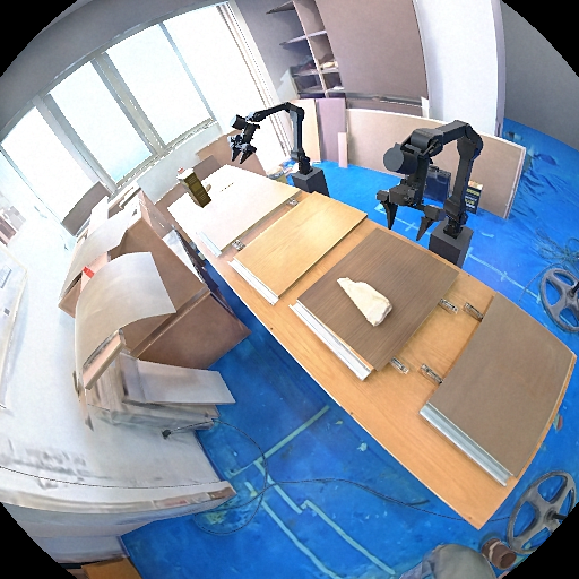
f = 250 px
Estimate the distance from the camera to the white cloth at (373, 304). Round it. Answer in a sentence.
Answer:
It's 0.69 meters away.
Which of the wooden door panel at (301, 250) or the point at (539, 373) is the shorter distance from the camera? Answer in a sentence.
Answer:
The point at (539, 373) is closer.
The point at (226, 205) — depth? Round it. Tell me briefly.
Answer:
Depth: 1.40 meters.
Which one is deeper in the image, the point at (510, 163) or the point at (36, 285)? Answer in a sentence.
Answer:
The point at (510, 163) lies farther out.
From the camera, how far is the point at (508, 338)? Round it. Answer in a sentence.
Answer:
The point at (508, 338) sits about 0.51 meters away.
What's the depth of the point at (321, 374) in this frame? Round it. Tell me briefly.
Answer:
Maybe 0.68 meters.
Could you estimate how far the point at (187, 464) is from the camera? Round it. Answer in a sentence.
Answer:
The camera is 0.96 meters from the point at (187, 464).
